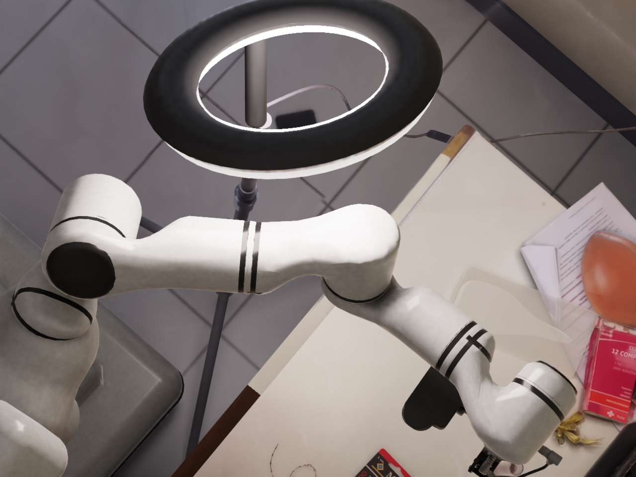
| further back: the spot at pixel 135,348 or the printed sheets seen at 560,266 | spot at pixel 135,348 |
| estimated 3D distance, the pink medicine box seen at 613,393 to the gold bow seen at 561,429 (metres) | 0.08 |
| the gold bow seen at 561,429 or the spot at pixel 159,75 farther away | gold bow seen at 561,429 |
